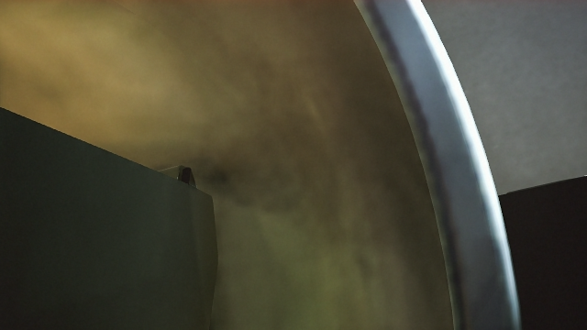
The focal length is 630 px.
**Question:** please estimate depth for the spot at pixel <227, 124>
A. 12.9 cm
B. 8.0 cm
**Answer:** A. 12.9 cm

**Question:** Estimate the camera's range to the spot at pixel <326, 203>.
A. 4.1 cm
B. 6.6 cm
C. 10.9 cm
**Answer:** C. 10.9 cm

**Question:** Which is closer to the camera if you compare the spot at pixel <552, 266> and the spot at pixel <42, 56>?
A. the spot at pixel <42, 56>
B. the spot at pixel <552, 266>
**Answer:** B. the spot at pixel <552, 266>

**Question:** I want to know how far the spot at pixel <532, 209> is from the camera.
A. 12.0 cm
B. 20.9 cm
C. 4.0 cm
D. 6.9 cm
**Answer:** D. 6.9 cm

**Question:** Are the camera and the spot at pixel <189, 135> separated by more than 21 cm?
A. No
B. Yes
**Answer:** A. No

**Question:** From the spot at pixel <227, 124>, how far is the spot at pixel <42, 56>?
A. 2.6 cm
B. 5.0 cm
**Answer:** B. 5.0 cm

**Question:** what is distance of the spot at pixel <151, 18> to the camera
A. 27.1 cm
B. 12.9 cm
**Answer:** B. 12.9 cm

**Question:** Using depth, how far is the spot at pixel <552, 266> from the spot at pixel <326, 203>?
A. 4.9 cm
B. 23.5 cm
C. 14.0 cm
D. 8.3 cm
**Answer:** A. 4.9 cm

